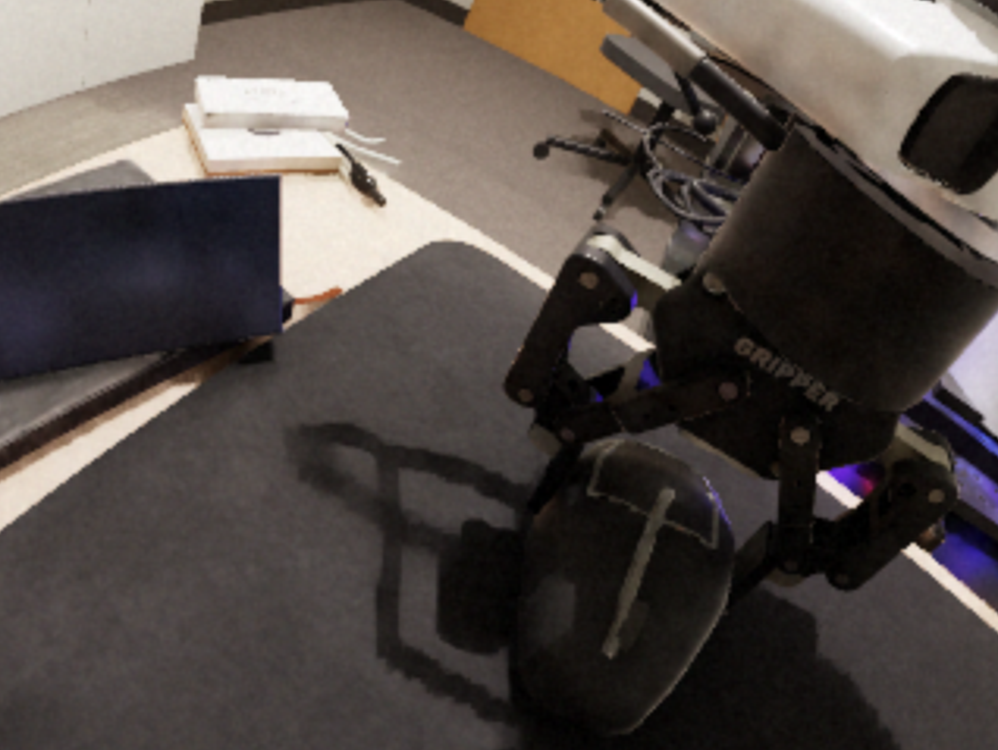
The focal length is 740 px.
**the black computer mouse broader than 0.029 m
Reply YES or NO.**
YES

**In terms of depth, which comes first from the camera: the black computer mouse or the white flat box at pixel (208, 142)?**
black computer mouse

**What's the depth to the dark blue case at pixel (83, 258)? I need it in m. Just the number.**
0.23

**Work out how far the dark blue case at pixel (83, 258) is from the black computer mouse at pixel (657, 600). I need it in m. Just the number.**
0.23

